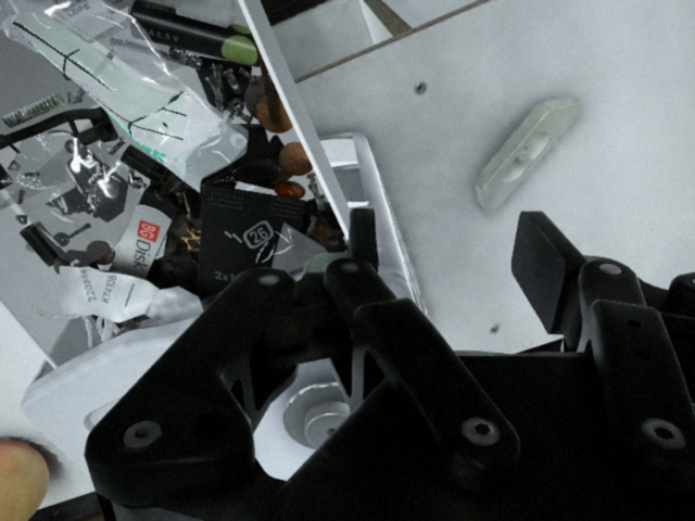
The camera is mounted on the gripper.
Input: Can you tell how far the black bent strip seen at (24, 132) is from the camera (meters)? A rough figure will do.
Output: 0.22
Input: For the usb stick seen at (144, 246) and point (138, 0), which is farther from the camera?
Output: usb stick seen at (144, 246)
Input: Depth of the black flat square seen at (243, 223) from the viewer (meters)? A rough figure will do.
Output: 0.24
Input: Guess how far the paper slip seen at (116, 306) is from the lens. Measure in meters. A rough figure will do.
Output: 0.24
